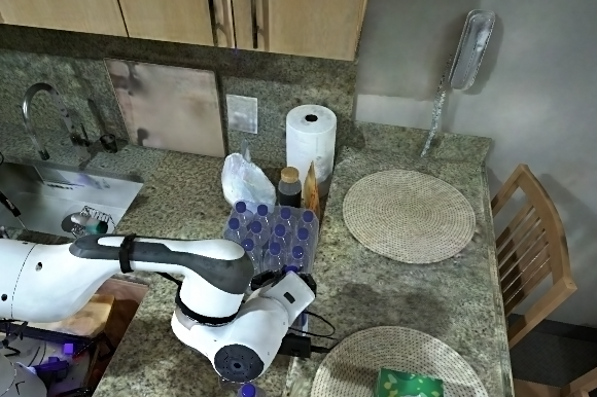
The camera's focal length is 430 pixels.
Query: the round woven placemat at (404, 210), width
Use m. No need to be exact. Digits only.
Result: 0.4
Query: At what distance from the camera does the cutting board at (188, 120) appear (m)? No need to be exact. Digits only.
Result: 1.6
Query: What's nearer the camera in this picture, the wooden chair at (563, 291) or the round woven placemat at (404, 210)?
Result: wooden chair
